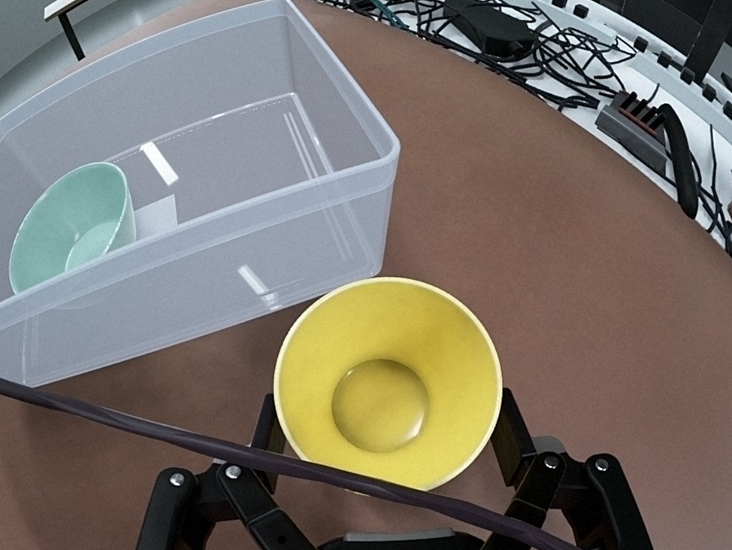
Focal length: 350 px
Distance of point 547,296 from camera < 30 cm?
yes
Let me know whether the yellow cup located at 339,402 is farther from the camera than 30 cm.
no
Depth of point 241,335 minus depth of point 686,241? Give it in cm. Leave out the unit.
-3.1
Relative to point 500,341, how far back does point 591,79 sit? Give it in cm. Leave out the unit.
14.8
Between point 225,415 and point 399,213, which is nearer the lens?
point 225,415
